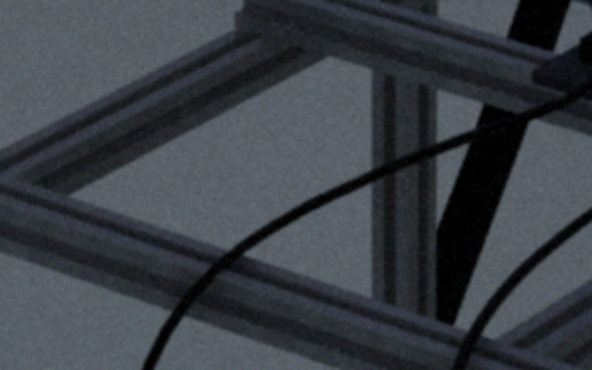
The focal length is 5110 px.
(1) Relative to the surface at (x=162, y=269), how far back does the surface at (x=419, y=98) sit?
Solution: 1.1 feet
(2) Between the surface at (x=293, y=35) and the surface at (x=162, y=269), how far is it?
Solution: 0.8 feet
(3) Estimate the true distance between the surface at (x=102, y=106) and the surface at (x=431, y=273).
Solution: 0.8 feet
(4) What depth would a depth sensor at the camera report for the surface at (x=431, y=273)?
Solution: 7.1 feet
